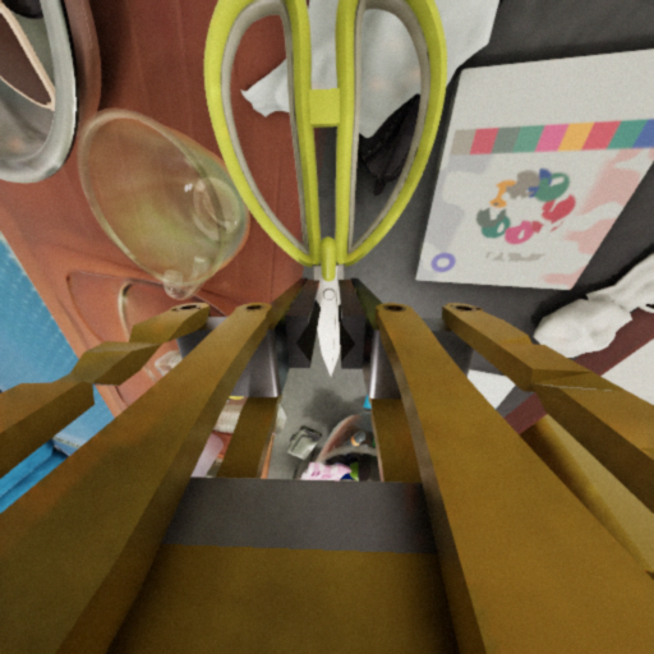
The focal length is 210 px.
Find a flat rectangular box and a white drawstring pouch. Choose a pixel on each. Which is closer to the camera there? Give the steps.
Flat rectangular box: at (534, 182), depth ≈ 14.8 cm
White drawstring pouch: at (612, 312), depth ≈ 17.3 cm
Depths: 14.8 < 17.3
Answer: flat rectangular box
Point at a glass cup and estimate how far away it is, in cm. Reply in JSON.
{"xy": [187, 242], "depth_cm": 22.1}
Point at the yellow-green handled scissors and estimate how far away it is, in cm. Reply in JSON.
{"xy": [327, 110], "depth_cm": 8.7}
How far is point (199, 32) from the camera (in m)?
0.15
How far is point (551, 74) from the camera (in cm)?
12.3
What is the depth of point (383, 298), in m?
0.23
